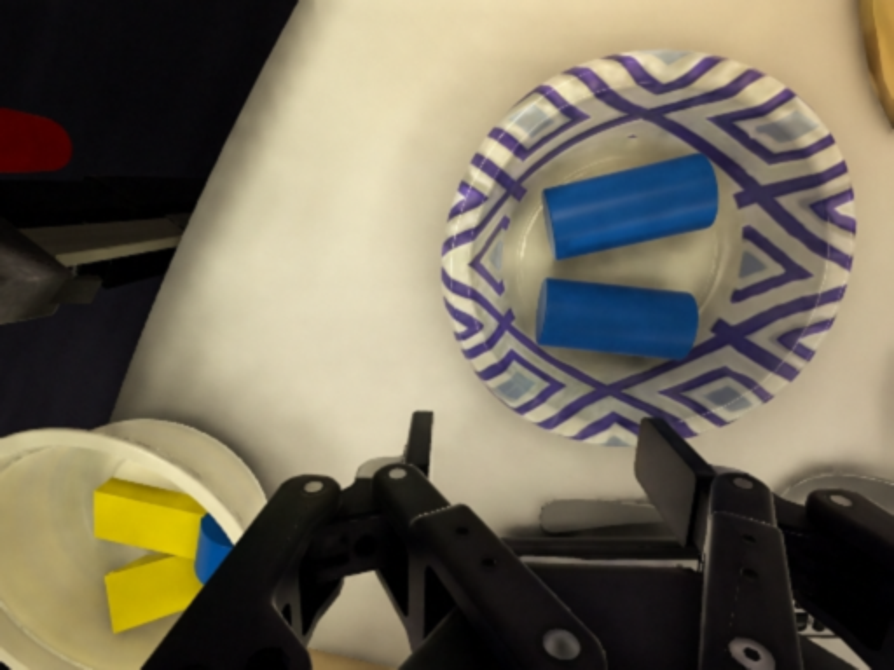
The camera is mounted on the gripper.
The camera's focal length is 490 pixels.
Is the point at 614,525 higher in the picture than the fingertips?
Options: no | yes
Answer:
no
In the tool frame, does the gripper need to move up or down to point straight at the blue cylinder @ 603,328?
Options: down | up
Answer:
up
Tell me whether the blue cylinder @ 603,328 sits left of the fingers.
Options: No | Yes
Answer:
No
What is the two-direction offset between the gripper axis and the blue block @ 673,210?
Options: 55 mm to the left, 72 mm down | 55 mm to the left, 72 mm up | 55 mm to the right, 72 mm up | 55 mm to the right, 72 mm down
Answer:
55 mm to the right, 72 mm up
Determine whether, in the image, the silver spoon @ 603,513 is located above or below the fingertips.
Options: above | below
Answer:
below
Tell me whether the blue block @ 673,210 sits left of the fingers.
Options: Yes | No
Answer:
No
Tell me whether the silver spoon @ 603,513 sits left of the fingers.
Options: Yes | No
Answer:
No
